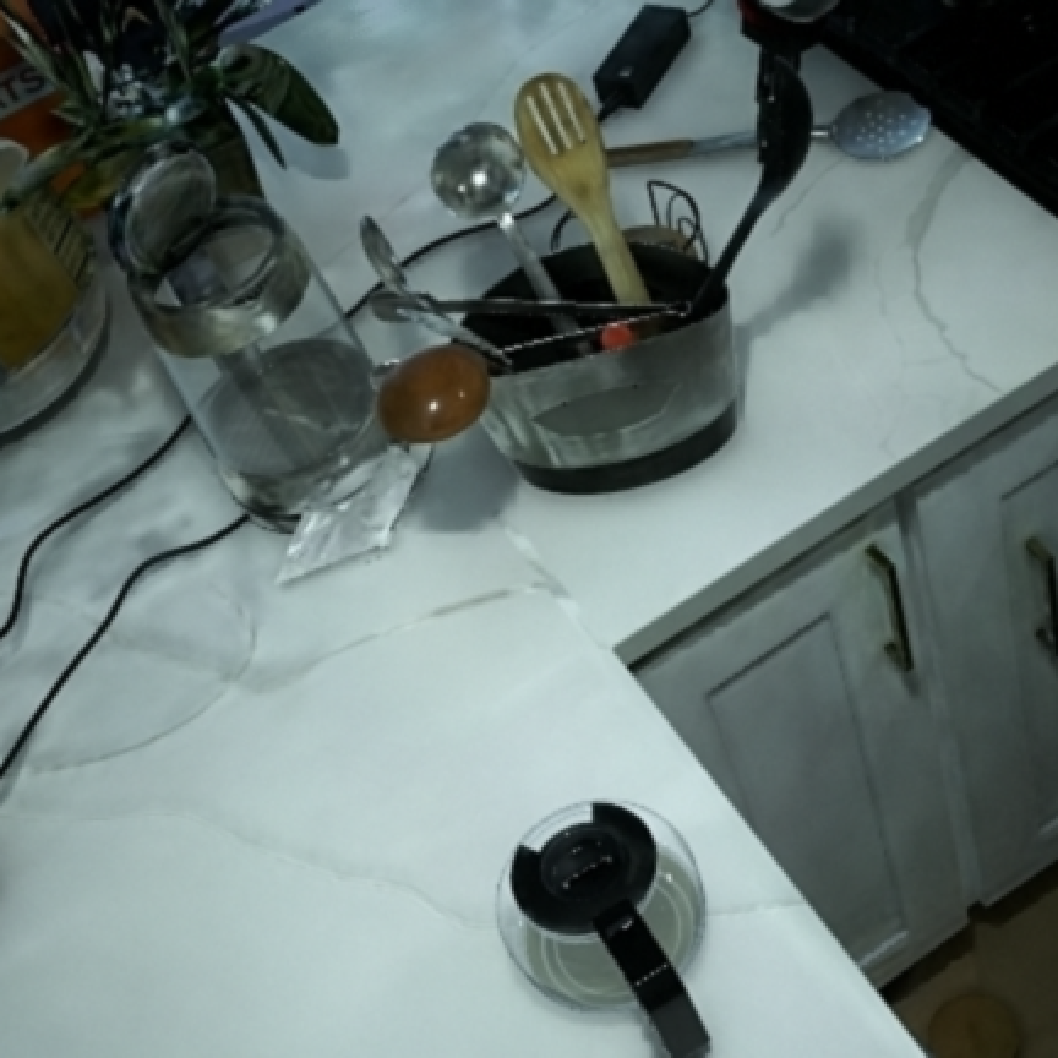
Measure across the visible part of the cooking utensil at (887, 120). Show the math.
Real size ≈ 8.1 cm
Endpoints: (837, 146), (920, 105)
Apparent size = √((920 − 837)² + (146 − 105)²) = 93 px
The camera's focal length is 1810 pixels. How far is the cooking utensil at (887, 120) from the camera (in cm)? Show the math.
Distance from the camera = focal length × real size / apparent size = 1810 × 8.1 / 93 = 157.6 cm
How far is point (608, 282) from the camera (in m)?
1.371
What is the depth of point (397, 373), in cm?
121.3
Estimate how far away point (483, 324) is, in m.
1.368
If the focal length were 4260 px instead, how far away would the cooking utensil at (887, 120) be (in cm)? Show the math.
Distance from the camera = focal length × real size / apparent size = 4260 × 8.1 / 93 = 371.0 cm
